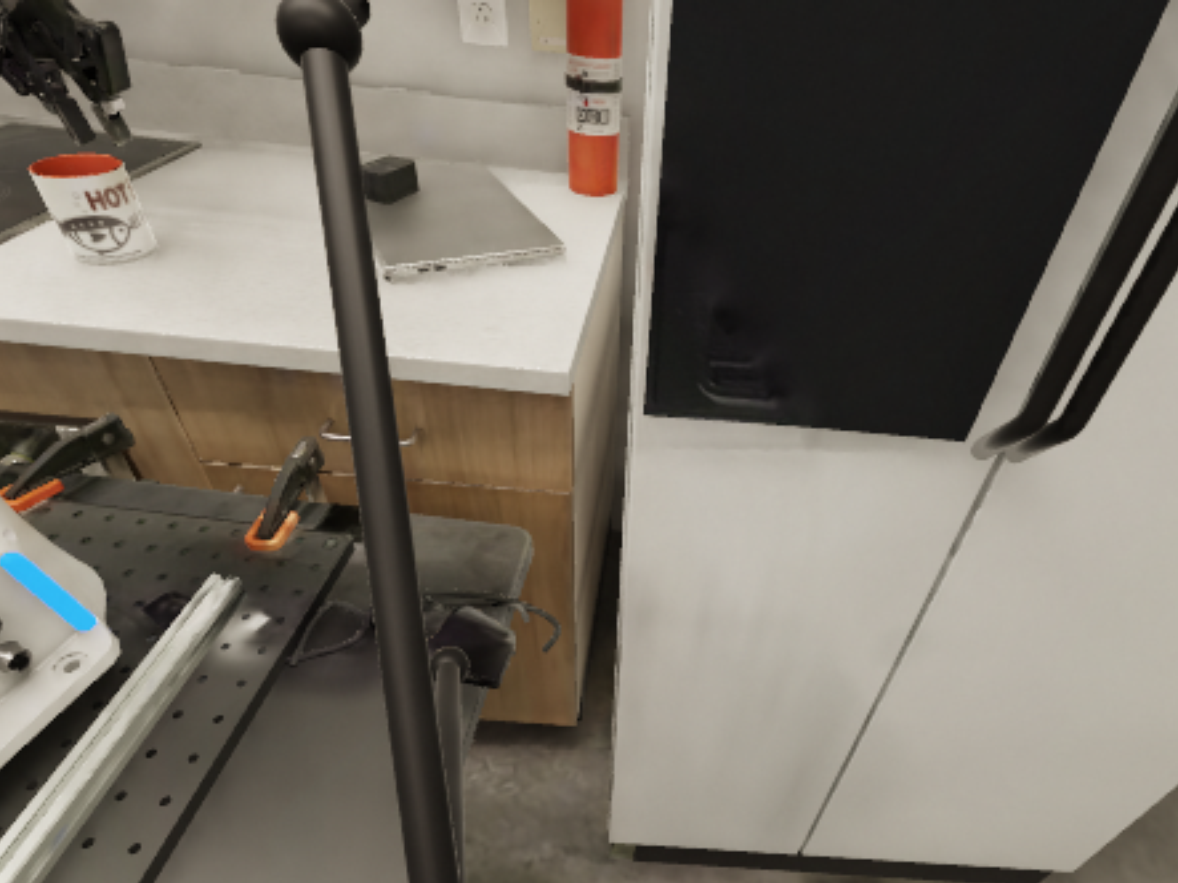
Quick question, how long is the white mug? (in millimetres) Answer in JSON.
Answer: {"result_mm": 127}
